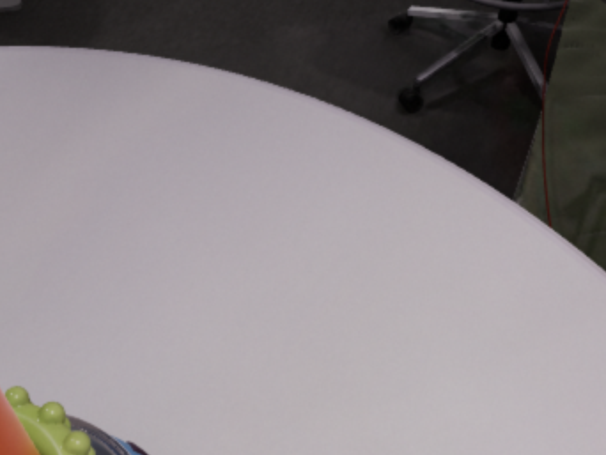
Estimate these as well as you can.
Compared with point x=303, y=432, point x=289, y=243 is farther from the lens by 0.07 m.
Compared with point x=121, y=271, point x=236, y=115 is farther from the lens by 0.09 m.
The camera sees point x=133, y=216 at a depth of 0.41 m.
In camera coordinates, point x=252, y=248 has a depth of 0.39 m.
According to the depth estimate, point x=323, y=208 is 0.41 m from the camera.
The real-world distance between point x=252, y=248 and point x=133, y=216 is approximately 0.07 m.
